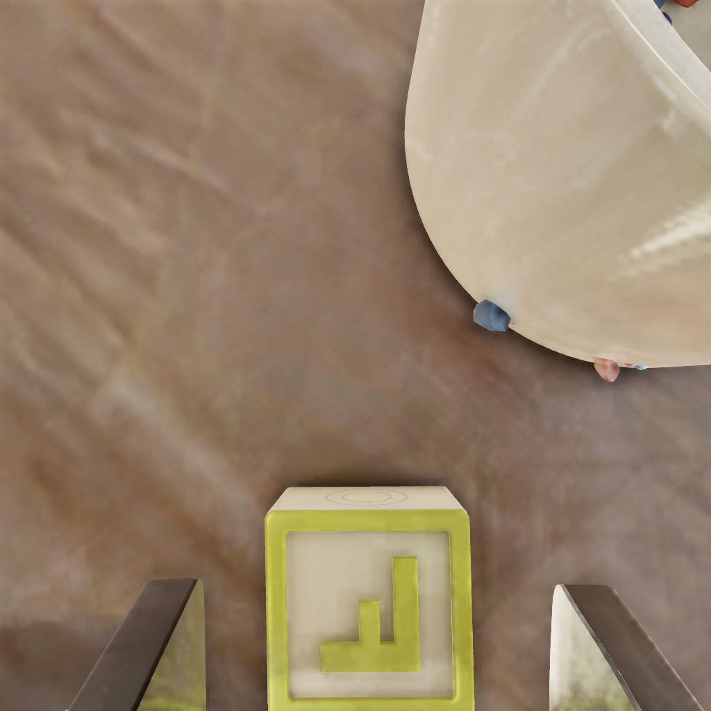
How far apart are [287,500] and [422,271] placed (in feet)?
0.16

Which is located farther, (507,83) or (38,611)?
(38,611)

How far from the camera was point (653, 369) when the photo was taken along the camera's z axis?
151mm

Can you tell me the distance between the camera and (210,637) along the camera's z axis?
149mm

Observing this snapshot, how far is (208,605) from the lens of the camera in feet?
0.49

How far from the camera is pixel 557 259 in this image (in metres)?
0.09

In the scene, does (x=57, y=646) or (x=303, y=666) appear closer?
(x=303, y=666)

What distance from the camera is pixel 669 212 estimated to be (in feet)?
0.20

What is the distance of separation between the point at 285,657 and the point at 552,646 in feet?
0.12

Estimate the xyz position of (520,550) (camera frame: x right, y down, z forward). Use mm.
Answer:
(29, 35, 150)

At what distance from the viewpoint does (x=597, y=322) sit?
4.05 inches

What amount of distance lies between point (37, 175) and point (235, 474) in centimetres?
6.4

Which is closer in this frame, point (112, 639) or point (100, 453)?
point (112, 639)

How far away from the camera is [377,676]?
4.67 inches

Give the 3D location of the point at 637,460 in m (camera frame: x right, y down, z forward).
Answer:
(0.050, 0.019, 0.150)

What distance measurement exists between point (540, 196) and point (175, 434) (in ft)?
0.30

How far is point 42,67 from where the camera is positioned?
15.3 cm

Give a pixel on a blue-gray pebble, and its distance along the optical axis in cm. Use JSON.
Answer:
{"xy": [485, 308], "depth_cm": 13.3}
